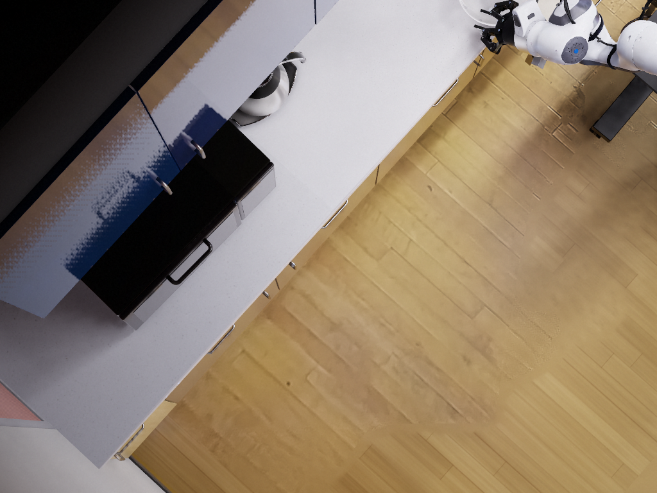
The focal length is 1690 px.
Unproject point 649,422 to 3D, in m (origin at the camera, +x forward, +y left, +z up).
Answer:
(5.049, -0.958, -0.526)

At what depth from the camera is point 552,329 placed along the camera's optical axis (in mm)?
5082

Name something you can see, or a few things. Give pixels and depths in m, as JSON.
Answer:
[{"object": "cupboard door", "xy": [88, 208], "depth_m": 3.213}]

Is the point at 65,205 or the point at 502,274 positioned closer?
the point at 65,205

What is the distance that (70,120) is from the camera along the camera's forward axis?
2.724 meters

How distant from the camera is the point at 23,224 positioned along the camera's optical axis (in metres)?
2.892

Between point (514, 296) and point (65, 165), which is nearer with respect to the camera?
point (65, 165)

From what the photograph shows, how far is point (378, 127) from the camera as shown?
4.275 metres

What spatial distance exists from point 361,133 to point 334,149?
0.261 feet

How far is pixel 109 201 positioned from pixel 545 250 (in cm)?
209.7

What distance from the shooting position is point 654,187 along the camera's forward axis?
5132mm

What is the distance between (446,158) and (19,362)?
1566 millimetres

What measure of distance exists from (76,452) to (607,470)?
1.721 meters

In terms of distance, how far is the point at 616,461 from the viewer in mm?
5036

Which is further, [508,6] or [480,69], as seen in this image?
[480,69]

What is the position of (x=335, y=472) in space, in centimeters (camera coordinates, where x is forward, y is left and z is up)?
(503.4, -2.0, -67.1)

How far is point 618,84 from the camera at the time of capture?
5.169 meters

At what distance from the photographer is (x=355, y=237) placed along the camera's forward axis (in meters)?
5.115
